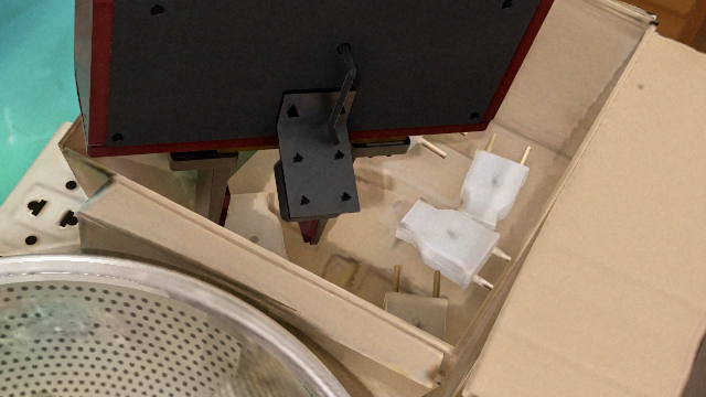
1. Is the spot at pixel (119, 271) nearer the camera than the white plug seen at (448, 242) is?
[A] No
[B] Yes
[B]
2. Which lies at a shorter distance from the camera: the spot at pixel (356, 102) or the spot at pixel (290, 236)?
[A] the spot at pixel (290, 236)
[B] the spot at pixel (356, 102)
[B]
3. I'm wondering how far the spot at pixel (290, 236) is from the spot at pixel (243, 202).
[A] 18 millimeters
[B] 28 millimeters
[B]
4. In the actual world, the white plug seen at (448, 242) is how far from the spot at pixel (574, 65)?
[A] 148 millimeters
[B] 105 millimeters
[B]
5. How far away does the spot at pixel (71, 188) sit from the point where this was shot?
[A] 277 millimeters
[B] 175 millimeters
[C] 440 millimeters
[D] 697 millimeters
[C]
